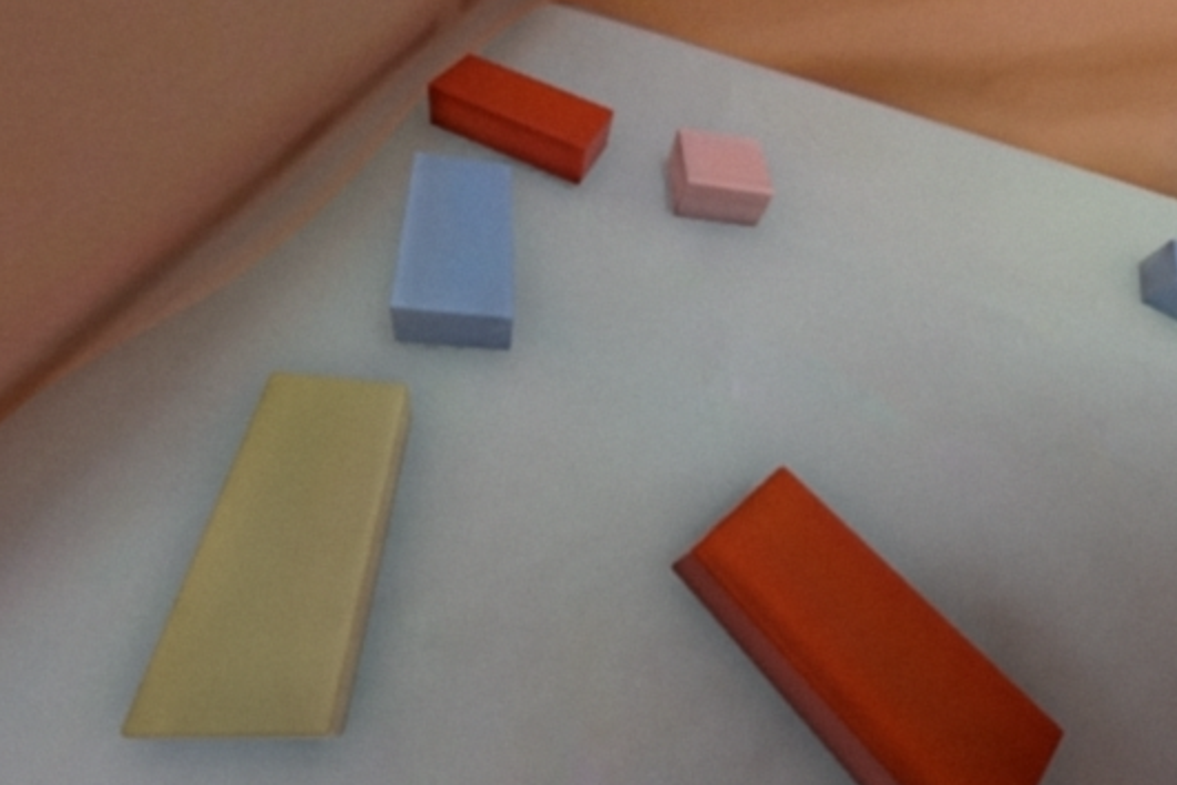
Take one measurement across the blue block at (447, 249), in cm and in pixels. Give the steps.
Physical size ≈ 2.8 cm
Edges: (399, 246), (513, 255)
Size in the image = √((513 - 399)² + (255 - 246)²) = 114 px
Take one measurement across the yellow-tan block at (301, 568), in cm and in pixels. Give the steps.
Physical size ≈ 2.9 cm
Edges: (197, 546), (376, 585)
Size in the image = √((376 - 197)² + (585 - 546)²) = 183 px
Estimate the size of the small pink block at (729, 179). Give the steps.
Physical size ≈ 3.4 cm
Edges: (667, 170), (770, 185)
Size in the image = √((770 - 667)² + (185 - 170)²) = 104 px
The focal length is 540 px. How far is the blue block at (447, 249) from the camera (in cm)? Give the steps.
Distance = focal length × physical size / size in the image = 540 × 2.8 / 114 = 13.3 cm
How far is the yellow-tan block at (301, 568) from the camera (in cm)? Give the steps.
Distance = focal length × physical size / size in the image = 540 × 2.9 / 183 = 8.6 cm
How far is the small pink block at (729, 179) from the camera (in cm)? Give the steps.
Distance = focal length × physical size / size in the image = 540 × 3.4 / 104 = 17.7 cm
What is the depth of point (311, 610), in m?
0.084
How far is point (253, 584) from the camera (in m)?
0.085
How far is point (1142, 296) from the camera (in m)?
0.199
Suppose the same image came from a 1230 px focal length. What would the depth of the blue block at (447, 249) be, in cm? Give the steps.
Distance = focal length × physical size / size in the image = 1230 × 2.8 / 114 = 30.2 cm
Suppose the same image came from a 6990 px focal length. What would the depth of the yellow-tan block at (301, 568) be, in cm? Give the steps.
Distance = focal length × physical size / size in the image = 6990 × 2.9 / 183 = 110.8 cm
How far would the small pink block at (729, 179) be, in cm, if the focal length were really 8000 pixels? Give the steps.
Distance = focal length × physical size / size in the image = 8000 × 3.4 / 104 = 261.5 cm
